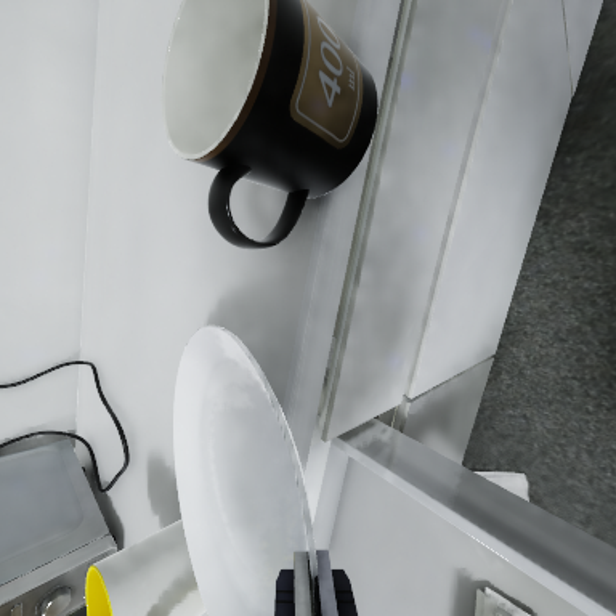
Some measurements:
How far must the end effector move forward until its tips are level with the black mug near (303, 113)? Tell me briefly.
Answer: 2.6 cm along the approach axis.
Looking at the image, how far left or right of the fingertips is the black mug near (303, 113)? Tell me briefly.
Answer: 0.2 cm to the left or so.
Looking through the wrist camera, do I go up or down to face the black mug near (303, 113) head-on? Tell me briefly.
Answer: Direction: up.
